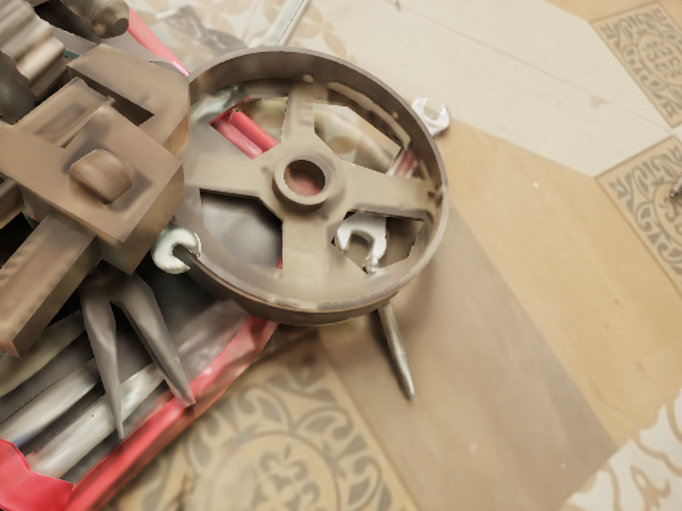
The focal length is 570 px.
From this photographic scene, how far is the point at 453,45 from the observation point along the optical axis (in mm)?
403

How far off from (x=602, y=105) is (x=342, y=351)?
0.977 ft

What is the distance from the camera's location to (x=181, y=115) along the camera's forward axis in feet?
0.804

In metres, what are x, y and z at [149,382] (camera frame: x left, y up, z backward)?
(0.079, -0.052, -0.236)

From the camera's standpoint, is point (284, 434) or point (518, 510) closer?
point (284, 434)

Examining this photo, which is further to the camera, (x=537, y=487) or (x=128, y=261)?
(x=537, y=487)

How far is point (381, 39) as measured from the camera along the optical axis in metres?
0.381

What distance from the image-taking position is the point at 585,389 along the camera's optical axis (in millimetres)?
322

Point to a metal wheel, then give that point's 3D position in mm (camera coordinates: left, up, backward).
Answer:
(305, 173), at (18, 43, -299)

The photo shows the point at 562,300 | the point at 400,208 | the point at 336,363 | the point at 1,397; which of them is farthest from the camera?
the point at 562,300

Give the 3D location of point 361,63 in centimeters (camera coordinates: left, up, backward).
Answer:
(-1.3, 12.3, -36.6)

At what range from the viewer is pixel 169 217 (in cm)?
23.9

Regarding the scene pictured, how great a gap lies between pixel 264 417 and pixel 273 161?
5.02 inches

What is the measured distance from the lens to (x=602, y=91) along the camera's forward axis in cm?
44.2

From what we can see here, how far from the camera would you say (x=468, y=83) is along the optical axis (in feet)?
1.288

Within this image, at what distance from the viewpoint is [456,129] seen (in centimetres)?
37.0

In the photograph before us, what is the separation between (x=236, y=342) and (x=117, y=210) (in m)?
0.076

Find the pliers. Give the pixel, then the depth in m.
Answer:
(92, 286), 0.231 m

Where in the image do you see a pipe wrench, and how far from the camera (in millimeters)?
(108, 178), 214 millimeters

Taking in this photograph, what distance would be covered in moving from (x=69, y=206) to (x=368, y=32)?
241 mm
